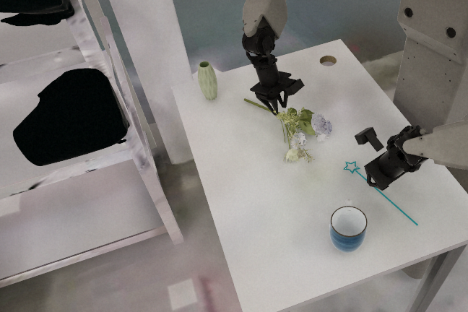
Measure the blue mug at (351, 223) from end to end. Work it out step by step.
Actual size: about 9.7 cm
Endpoints: (332, 243), (363, 213)
Size in the image = sqrt((363 - 332)^2 + (243 - 213)^2) = 43 px
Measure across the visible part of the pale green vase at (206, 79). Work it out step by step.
Actual size: about 12.6 cm
Endpoints: (202, 61), (212, 100)
Size in the image = sqrt((212 - 202)^2 + (100 - 61)^2) = 40 px
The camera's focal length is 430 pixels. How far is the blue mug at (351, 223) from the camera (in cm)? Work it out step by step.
Depth = focal length * actual size / size in the image = 430 * 9.7 / 43 = 97.0 cm
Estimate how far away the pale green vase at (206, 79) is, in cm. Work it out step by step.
Depth = focal length * actual size / size in the image = 430 * 12.6 / 40 = 135.4 cm
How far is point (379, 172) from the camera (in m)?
0.975
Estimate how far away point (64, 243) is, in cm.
177.2
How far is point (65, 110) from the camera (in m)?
1.143
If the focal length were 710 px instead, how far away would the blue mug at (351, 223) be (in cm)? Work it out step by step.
Depth = focal length * actual size / size in the image = 710 * 9.7 / 43 = 160.2 cm
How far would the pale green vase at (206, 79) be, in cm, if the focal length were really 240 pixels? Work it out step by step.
Depth = focal length * actual size / size in the image = 240 * 12.6 / 40 = 75.6 cm
